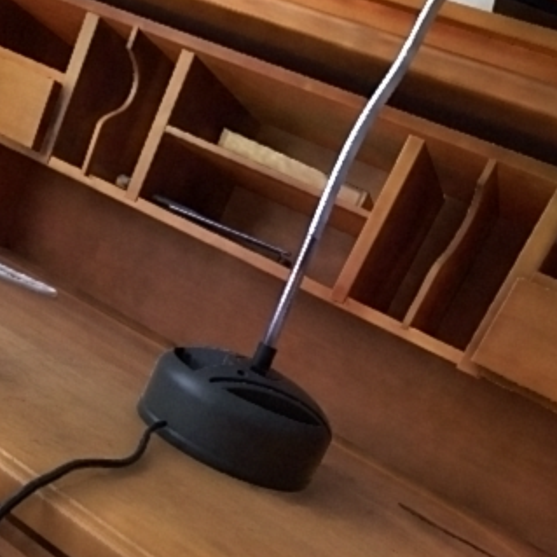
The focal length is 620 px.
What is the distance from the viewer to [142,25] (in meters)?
0.774

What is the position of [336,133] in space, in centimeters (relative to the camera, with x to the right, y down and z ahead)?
(6.4, -15.5, 79.8)

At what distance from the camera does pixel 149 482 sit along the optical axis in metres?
0.373

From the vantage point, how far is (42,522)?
0.977 ft

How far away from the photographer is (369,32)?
62.0cm

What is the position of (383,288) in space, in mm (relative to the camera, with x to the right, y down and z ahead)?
(120, 21, 756)

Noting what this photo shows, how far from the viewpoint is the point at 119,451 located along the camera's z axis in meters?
0.403

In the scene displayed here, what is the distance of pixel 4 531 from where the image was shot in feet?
1.047

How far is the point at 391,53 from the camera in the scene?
2.010 ft

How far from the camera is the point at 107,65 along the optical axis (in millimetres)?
837

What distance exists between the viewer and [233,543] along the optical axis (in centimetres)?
34.1
